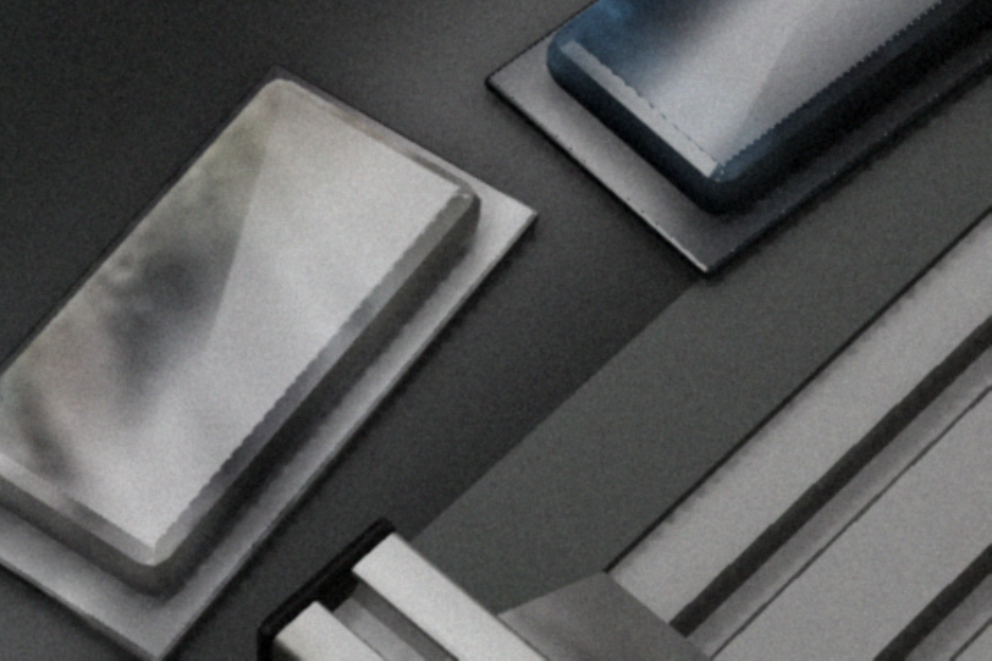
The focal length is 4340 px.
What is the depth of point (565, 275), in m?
0.79
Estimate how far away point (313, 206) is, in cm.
77.5
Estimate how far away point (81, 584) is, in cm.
74.3
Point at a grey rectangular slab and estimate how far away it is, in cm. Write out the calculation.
Position in the image: (291, 350)
Edge pixels: (20, 581), (399, 132)
Size in the image = sqrt((399 - 20)^2 + (581 - 132)^2) = 588 px
Real size ≈ 10.9 cm
Depth = focal length * real size / size in the image = 4340 * 10.9 / 588 = 80.5 cm
